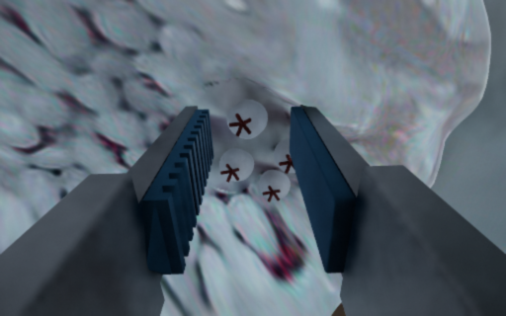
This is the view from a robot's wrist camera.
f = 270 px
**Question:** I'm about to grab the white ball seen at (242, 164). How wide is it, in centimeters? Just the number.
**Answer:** 1.4

